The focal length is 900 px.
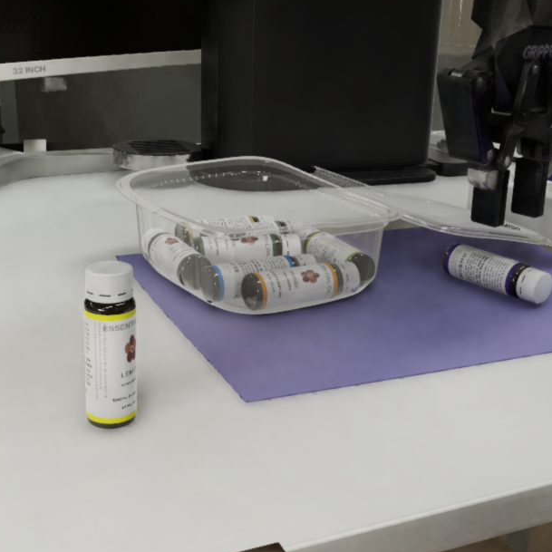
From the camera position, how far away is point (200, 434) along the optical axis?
42.2 centimetres

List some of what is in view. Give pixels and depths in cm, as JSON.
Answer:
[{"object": "clear plastic box", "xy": [305, 267], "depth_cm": 55.9}, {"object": "white vial", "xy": [491, 269], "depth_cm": 61.0}]

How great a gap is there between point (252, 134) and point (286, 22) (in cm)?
11.0

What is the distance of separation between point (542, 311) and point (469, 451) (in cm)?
20.3

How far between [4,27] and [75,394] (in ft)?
1.65

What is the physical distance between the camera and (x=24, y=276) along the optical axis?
62.8 cm

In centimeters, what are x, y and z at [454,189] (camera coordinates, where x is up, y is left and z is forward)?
(8.8, -18.3, 92.5)

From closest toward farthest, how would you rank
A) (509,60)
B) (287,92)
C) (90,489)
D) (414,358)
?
(90,489)
(414,358)
(509,60)
(287,92)

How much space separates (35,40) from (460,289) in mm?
493

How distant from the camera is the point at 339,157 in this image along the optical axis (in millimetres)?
925

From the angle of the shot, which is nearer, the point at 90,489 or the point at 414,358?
the point at 90,489

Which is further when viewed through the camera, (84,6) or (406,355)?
(84,6)

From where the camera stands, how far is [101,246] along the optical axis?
0.70m

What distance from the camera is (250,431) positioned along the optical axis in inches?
16.79

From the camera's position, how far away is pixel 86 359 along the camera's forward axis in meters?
0.42

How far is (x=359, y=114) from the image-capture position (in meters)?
0.92

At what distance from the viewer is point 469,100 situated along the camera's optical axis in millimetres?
530

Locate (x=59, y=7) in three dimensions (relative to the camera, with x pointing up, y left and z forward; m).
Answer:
(0.262, 0.211, 0.880)
